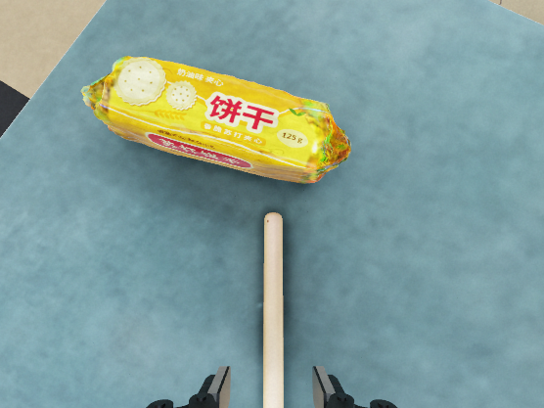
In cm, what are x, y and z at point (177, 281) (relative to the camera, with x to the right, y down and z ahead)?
(-7.8, 6.4, 23.1)

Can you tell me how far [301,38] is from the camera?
0.266 meters

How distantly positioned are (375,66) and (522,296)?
235mm

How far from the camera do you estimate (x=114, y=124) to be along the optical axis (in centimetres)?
20.7

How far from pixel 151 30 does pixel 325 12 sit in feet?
0.550

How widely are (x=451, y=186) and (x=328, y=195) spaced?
0.108 m

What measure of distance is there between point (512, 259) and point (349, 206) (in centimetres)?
14.2

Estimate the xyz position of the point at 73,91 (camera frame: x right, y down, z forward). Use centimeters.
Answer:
(-18.2, -10.3, 25.7)

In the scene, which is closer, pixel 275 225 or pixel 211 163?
pixel 275 225

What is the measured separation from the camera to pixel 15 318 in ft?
0.740

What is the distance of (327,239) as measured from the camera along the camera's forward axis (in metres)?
0.237

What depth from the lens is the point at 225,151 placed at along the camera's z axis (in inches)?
7.64

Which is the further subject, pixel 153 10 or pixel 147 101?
pixel 153 10

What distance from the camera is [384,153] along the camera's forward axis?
249mm

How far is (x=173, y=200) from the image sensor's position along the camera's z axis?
0.792 feet

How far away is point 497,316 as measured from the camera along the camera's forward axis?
0.227m

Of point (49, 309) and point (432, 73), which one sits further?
point (432, 73)

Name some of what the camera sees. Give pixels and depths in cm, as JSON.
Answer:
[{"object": "yellow biscuit pack", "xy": [127, 102], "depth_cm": 19.5}, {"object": "drumstick", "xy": [276, 381], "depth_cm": 20.5}]
